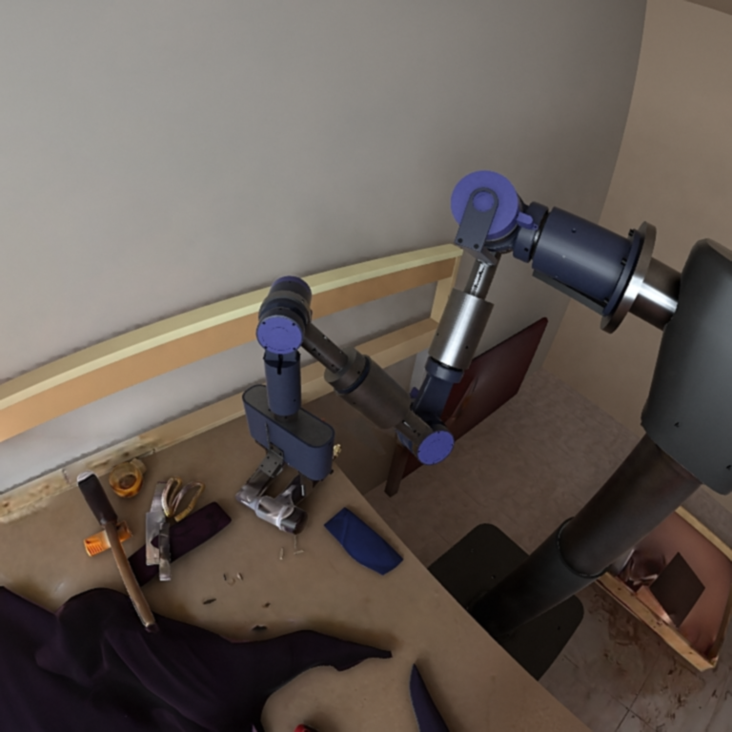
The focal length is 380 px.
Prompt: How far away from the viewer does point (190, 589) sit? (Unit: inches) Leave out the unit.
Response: 20.5

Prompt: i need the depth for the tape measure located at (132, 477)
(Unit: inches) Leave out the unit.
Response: 25.0

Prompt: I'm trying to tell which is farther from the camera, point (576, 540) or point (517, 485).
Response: point (517, 485)

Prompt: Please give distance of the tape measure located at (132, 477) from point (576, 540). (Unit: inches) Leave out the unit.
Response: 35.1

